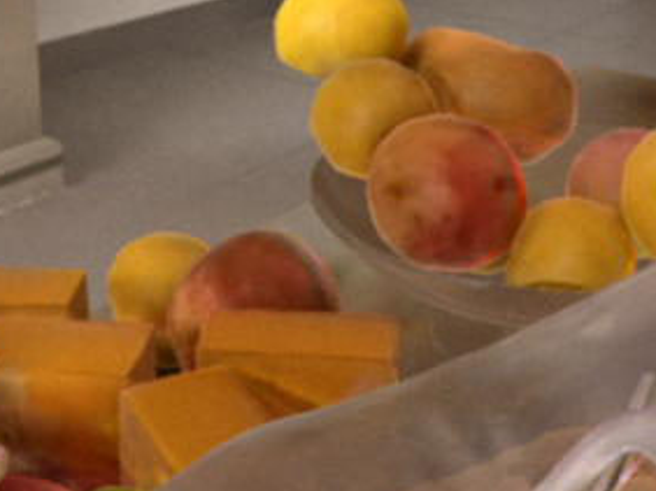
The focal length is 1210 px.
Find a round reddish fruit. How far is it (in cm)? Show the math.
Location: (440, 205)
Opposite edges: (367, 193), (525, 193)
Span in the image = 525 - 367 = 158 px
Actual span: about 8.6 cm
Distance = focal length * actual span / span in the image = 1210 * 8.6 / 158 = 65.9 cm
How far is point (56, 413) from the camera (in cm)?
52.8
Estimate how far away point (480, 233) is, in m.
0.643
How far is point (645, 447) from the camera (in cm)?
21.3
